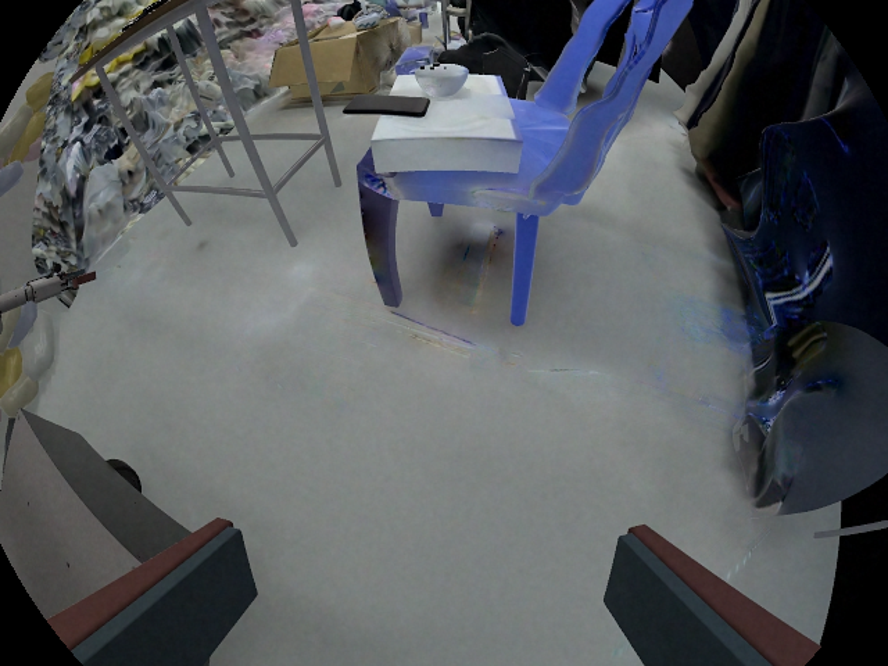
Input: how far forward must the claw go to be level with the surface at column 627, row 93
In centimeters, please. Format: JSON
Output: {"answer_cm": 19.7}
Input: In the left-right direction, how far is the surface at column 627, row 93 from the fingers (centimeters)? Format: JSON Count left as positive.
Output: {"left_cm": -21.5}
